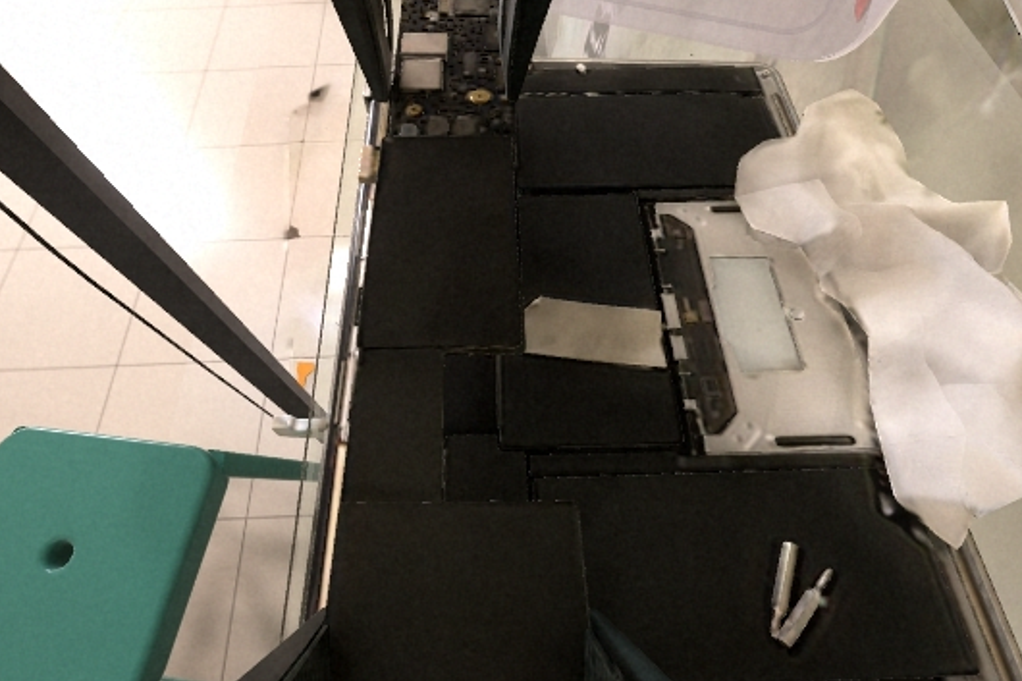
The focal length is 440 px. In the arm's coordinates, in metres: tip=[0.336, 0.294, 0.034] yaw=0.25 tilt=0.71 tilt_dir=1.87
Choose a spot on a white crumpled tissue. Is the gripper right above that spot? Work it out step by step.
White crumpled tissue: pixel (961, 411)
Spot straight below the gripper: (466, 617)
Offset right in the image ~ 0.159 m
Offset up in the image ~ 0.062 m
Image right, in the arm's axes = (cos(yaw), sin(yaw)) = (cos(0.25), sin(0.25)) = (0.969, 0.247)
Image up, in the arm's axes = (-sin(yaw), cos(yaw)) = (-0.247, 0.969)
Move = offset right * image right + offset up * image up = 0.159 * (0.969, 0.247) + 0.062 * (-0.247, 0.969) = (0.139, 0.099) m
Goal = tip + move = (0.336, 0.294) + (0.139, 0.099) = (0.475, 0.393) m
Length of the move = sqrt(0.139**2 + 0.099**2) = 0.171 m
Lined up (within 0.02 m)? 0.171 >= 0.02, so no
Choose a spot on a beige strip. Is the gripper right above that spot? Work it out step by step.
Beige strip: pixel (596, 332)
Spot straight below the gripper: (466, 617)
Offset right in the image ~ 0.049 m
Offset up in the image ~ 0.097 m
Image right, in the arm's axes = (cos(yaw), sin(yaw)) = (cos(0.25), sin(0.25)) = (0.969, 0.247)
Image up, in the arm's axes = (-sin(yaw), cos(yaw)) = (-0.247, 0.969)
Move = offset right * image right + offset up * image up = 0.049 * (0.969, 0.247) + 0.097 * (-0.247, 0.969) = (0.024, 0.106) m
Goal = tip + move = (0.336, 0.294) + (0.024, 0.106) = (0.360, 0.400) m
Length of the move = sqrt(0.024**2 + 0.106**2) = 0.109 m
Lined up (within 0.02 m)? 0.109 >= 0.02, so no
